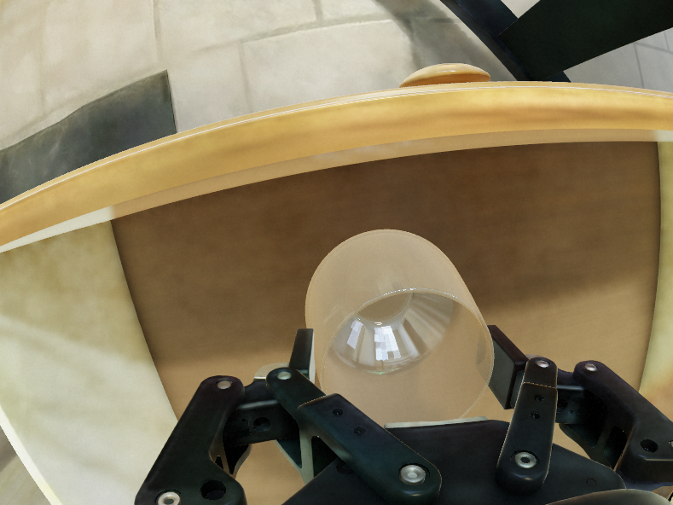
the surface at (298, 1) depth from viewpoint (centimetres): 57.9
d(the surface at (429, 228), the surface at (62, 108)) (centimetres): 79.0
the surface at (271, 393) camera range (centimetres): 10.6
